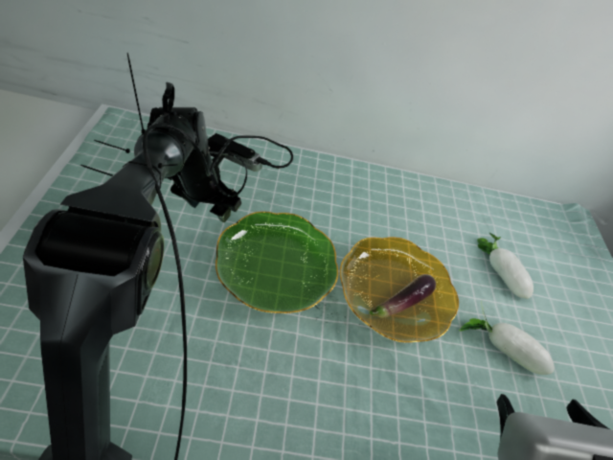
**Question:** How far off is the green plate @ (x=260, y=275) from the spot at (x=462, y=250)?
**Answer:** 49.3 centimeters

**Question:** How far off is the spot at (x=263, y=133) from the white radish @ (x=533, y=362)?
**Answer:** 81.9 centimeters

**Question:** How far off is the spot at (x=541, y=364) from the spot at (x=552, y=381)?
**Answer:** 6.4 centimeters

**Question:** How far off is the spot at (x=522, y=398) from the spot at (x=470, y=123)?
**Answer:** 63.3 centimeters

